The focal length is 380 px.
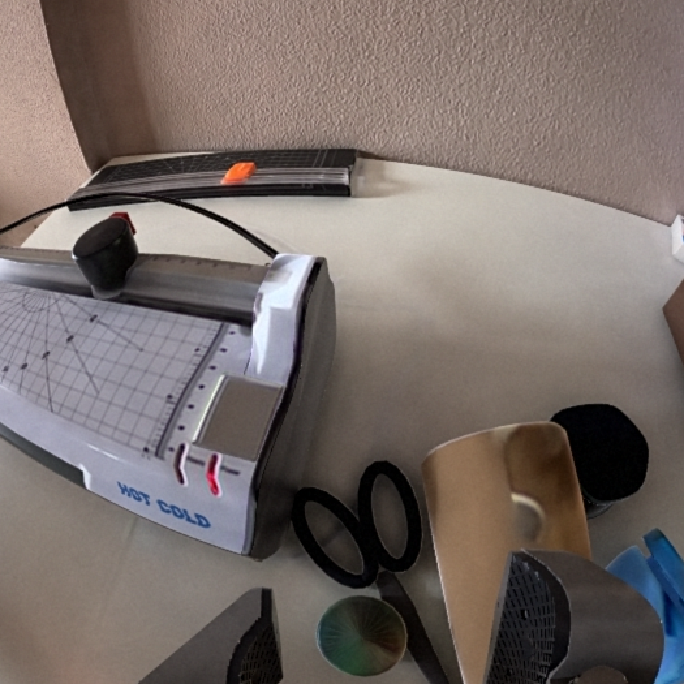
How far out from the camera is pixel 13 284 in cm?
21.1

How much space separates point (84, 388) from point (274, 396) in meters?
0.098

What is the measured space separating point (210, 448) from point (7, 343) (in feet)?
0.550

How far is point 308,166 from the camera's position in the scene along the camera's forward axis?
37.3 cm

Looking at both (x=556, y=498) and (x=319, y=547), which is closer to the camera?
(x=556, y=498)

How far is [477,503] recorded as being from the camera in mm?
127

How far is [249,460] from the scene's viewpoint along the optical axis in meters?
0.135

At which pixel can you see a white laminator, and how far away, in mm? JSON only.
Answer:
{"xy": [147, 353], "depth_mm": 169}

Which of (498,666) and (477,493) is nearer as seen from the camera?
(498,666)

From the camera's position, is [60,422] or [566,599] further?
[60,422]

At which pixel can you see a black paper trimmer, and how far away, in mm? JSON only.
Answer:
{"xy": [197, 176], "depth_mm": 363}

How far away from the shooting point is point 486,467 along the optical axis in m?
0.131

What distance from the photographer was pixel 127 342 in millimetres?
174

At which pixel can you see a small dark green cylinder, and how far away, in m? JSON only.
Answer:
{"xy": [360, 620], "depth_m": 0.120}

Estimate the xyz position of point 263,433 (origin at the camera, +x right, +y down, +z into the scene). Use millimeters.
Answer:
(-30, 34, 141)

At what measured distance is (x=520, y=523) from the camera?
11.5cm

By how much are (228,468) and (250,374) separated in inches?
1.69

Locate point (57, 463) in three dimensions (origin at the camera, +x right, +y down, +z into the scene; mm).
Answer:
(-158, 66, 166)

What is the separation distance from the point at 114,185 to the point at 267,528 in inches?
16.53

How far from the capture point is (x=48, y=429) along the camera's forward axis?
0.152 meters
